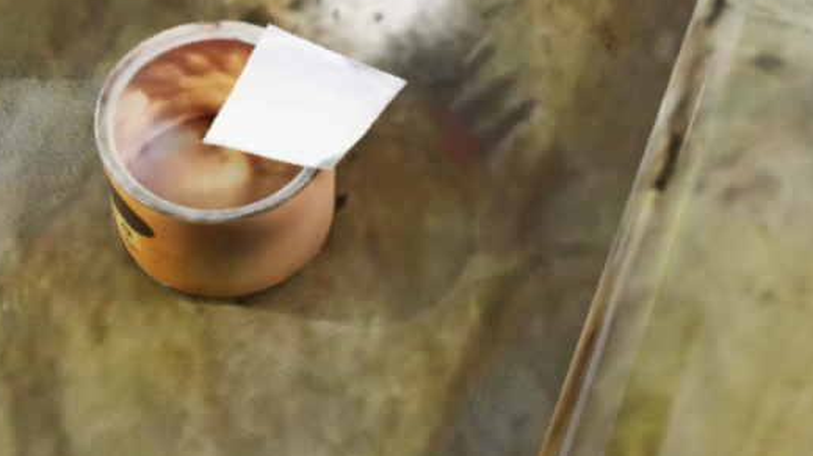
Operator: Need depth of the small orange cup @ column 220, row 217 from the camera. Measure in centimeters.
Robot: In camera coordinates, the small orange cup @ column 220, row 217 has a depth of 51.2 cm.
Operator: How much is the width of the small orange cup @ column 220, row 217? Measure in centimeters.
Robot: The small orange cup @ column 220, row 217 measures 9.4 cm across.
